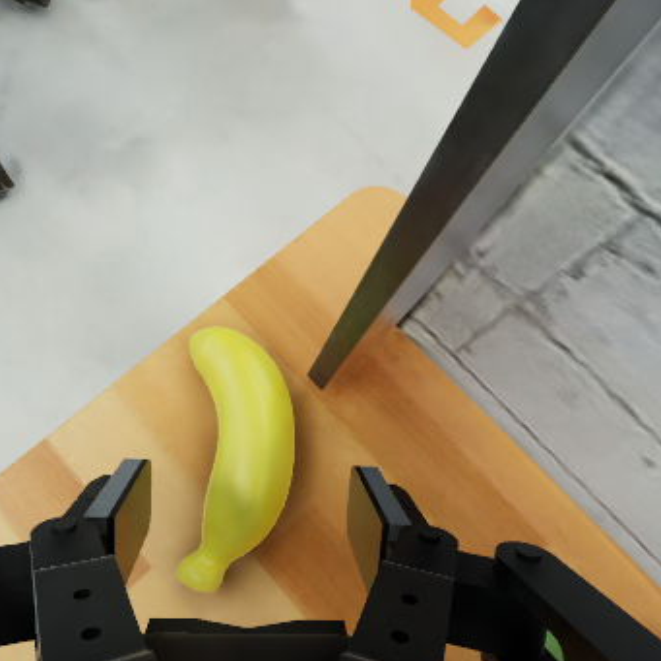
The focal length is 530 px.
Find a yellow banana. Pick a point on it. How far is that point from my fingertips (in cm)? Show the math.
Where the fingertips would meet: at (249, 500), depth ≈ 15.0 cm
Yellow banana: at (249, 378), depth ≈ 18.5 cm
Forward = object depth - fingertip depth = 18.5 - 15.0 = 3.5 cm
Right of the fingertips ≈ -0.3 cm
Down from the fingertips ≈ -3.3 cm
Straight-line distance = √(forward² + right² + down²) = √(3.5² + (-0.3)² + (-3.3)²) = 4.8 cm
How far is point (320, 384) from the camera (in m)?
0.213
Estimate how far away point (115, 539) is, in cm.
11.3
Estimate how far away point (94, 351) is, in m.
0.795
